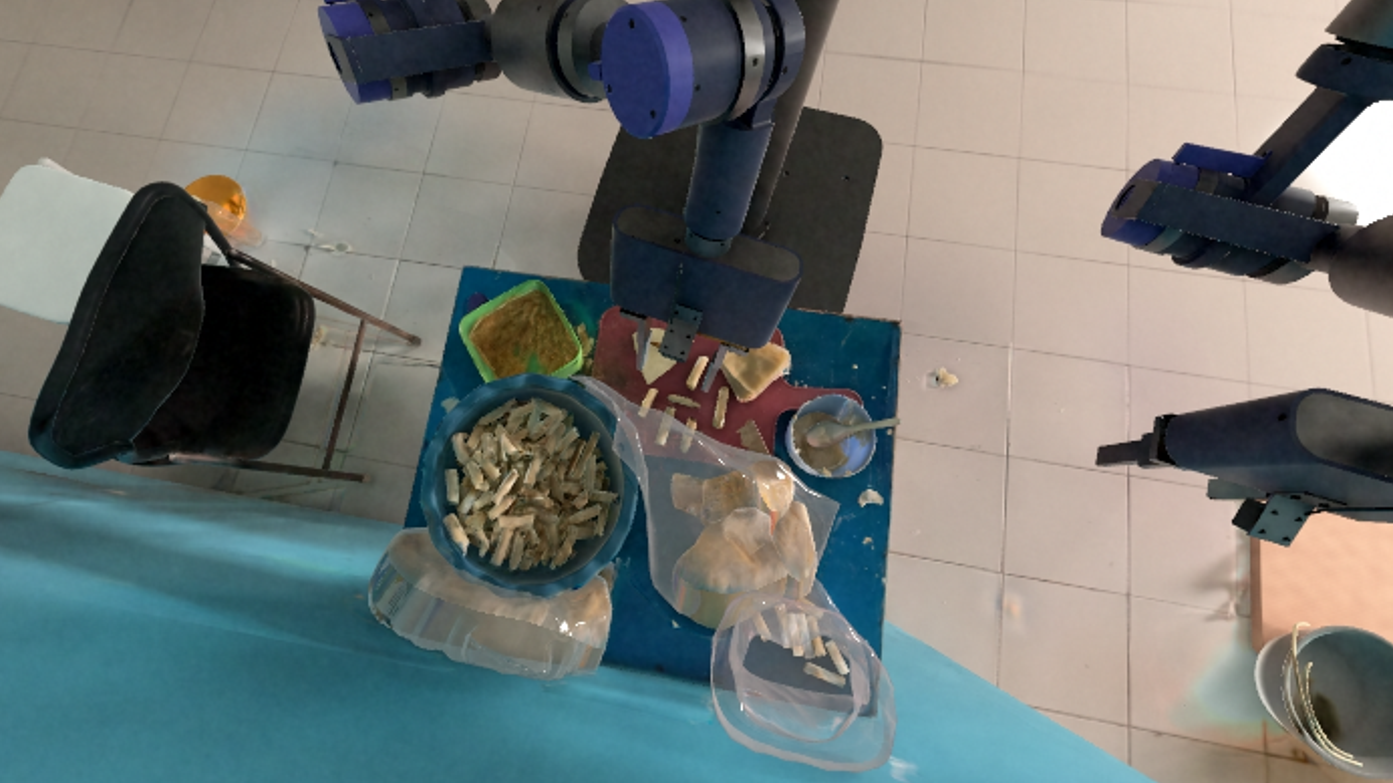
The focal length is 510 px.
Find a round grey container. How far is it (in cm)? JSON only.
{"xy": [1341, 677], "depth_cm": 118.7}
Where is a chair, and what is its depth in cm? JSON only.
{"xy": [216, 371], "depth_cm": 104.1}
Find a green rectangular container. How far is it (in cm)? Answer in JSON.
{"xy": [518, 357], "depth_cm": 68.1}
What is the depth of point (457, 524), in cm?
55.7
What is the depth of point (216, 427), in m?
1.025
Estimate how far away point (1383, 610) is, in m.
1.220
